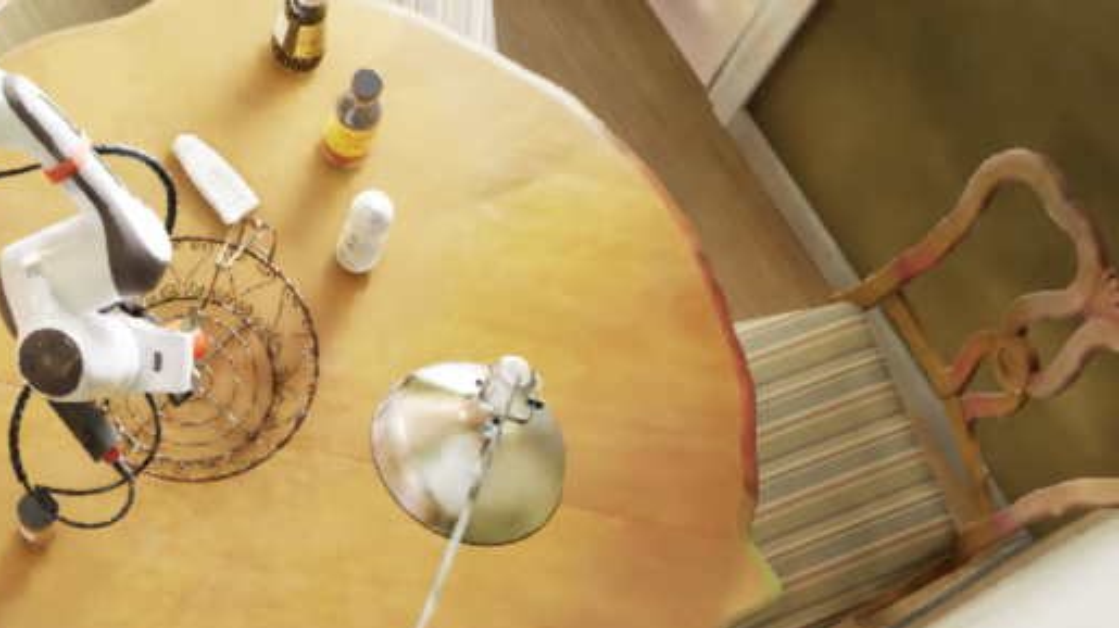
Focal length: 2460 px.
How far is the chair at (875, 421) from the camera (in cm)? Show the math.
Physical size ≈ 42.4 cm
Edge pixels: (819, 306), (949, 573)
Size in the image = √((949 - 819)² + (573 - 306)²) = 297 px
Distance = focal length · physical size / size in the image = 2460 · 42.4 / 297 = 351.2 cm
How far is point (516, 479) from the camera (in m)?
2.480
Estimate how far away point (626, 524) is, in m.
3.092
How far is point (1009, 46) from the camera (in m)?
3.214
